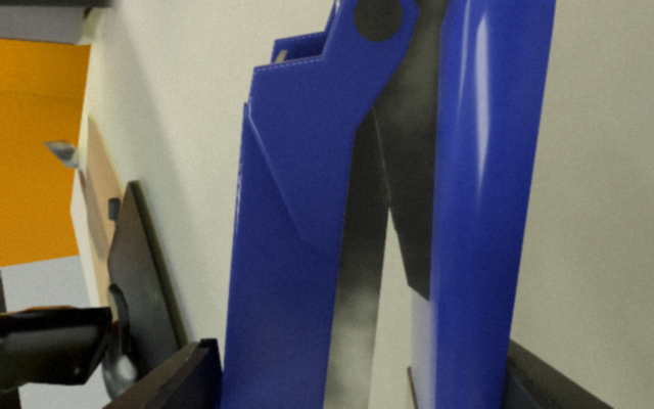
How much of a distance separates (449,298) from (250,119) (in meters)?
0.038

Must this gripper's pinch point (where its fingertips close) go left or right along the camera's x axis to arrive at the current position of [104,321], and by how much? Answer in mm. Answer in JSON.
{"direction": "left", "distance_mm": 171}

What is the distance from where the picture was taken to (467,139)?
6.0cm

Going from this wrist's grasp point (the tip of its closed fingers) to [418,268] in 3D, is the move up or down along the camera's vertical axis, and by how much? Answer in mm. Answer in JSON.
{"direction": "up", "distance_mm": 21}

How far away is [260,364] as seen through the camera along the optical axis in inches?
3.20

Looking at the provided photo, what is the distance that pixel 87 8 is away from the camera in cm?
48.3

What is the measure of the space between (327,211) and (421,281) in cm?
2.1

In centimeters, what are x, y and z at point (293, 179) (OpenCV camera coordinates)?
(-0.4, -0.3, 6.4)

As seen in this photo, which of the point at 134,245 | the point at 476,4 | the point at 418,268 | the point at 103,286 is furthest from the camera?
the point at 103,286

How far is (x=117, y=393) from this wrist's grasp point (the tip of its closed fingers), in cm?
43.9

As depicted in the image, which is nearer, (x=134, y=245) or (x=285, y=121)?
(x=285, y=121)

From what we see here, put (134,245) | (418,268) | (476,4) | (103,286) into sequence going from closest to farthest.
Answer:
(476,4) → (418,268) → (134,245) → (103,286)

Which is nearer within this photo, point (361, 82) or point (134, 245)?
point (361, 82)

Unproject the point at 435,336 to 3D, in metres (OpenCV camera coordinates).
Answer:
(0.017, 0.021, 0.077)

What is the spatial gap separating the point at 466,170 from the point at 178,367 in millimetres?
58

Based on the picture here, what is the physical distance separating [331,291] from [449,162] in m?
0.027

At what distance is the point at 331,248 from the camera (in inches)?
2.72

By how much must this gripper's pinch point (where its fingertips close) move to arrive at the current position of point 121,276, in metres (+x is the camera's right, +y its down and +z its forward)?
(-0.217, 0.043, 0.409)

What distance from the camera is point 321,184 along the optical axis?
0.212 ft

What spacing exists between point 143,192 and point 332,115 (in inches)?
16.39

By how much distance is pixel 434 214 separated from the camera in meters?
0.070

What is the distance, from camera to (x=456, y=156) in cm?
6.2

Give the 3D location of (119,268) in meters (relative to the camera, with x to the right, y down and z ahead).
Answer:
(-0.217, 0.067, 0.509)

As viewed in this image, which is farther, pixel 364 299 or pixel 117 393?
pixel 117 393

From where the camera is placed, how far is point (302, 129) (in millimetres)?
61

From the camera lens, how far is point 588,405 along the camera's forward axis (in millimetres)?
63
